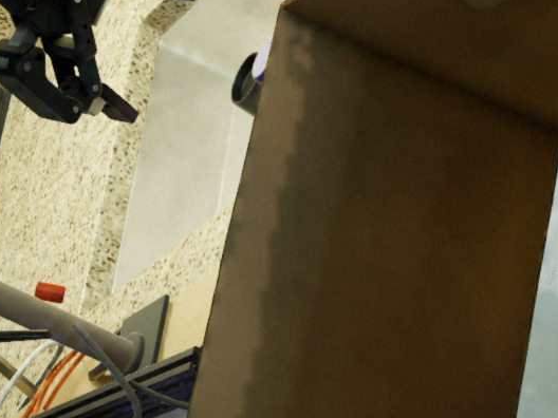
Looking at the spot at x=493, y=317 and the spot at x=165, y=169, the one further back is the spot at x=165, y=169.
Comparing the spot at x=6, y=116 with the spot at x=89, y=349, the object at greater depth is the spot at x=6, y=116.
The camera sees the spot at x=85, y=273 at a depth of two hundred three centimetres.
